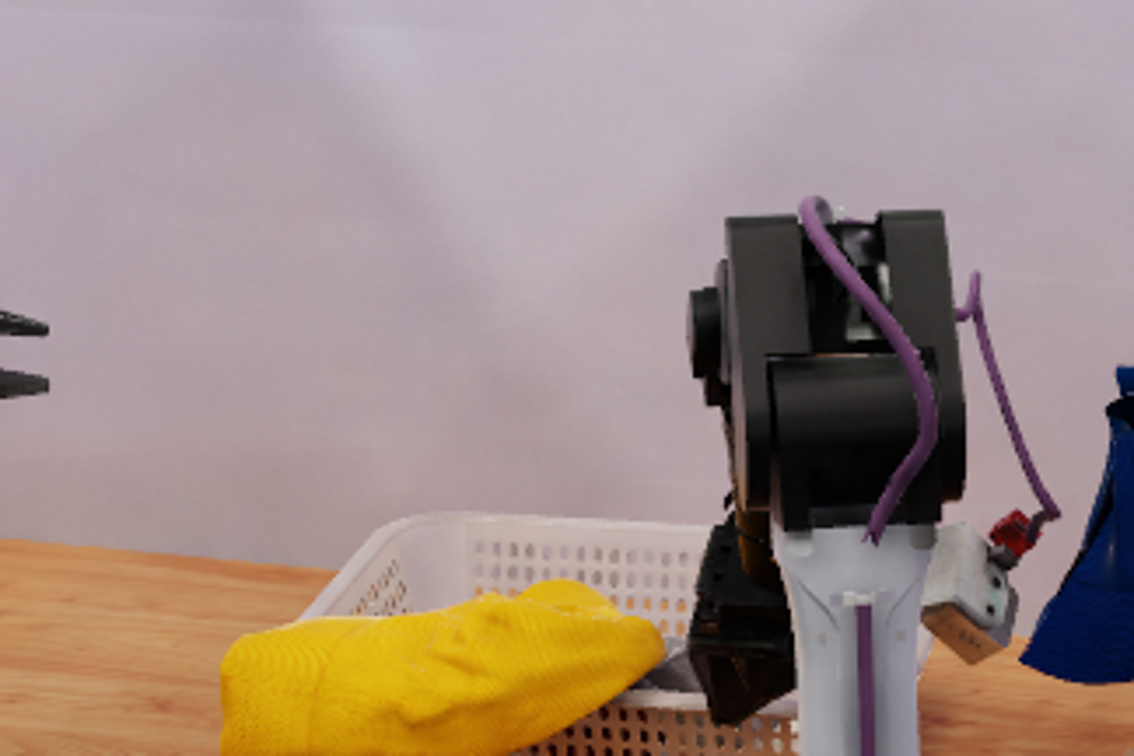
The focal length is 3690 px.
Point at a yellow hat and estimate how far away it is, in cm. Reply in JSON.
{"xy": [498, 656], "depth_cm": 191.8}
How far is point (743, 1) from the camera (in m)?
2.23
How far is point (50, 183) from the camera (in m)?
2.41
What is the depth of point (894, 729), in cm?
151.2
